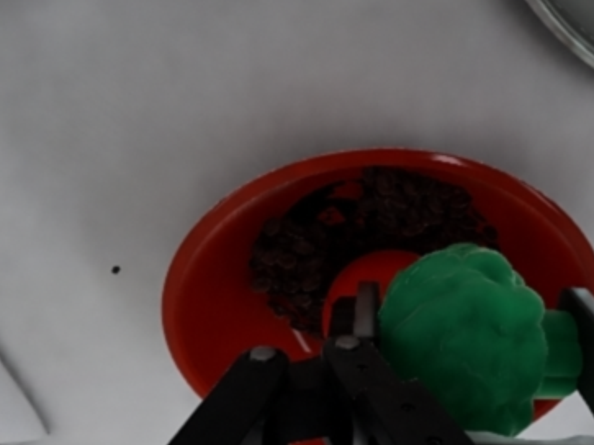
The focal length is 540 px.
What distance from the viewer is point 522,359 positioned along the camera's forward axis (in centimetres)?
11.4

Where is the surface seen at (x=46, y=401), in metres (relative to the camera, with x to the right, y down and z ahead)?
(-0.148, 0.107, 0.332)

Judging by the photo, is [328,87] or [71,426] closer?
[328,87]

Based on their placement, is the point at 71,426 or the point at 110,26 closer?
the point at 110,26

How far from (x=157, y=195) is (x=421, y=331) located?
0.151 m

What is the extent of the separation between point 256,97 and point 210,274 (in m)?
0.070

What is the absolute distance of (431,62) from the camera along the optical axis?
0.194 metres

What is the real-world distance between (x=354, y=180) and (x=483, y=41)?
6.8 cm

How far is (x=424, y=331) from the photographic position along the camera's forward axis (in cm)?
12.0

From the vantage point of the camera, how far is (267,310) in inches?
9.83

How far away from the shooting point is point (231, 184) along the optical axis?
0.232m

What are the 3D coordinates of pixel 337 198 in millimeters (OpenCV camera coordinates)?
(17, -10, 221)

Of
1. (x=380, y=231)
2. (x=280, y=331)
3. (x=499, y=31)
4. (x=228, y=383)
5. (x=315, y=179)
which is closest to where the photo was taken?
(x=228, y=383)

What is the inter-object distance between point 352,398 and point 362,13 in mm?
136

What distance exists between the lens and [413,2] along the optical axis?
183 millimetres

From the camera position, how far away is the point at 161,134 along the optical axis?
0.222 m

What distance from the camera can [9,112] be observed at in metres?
0.224
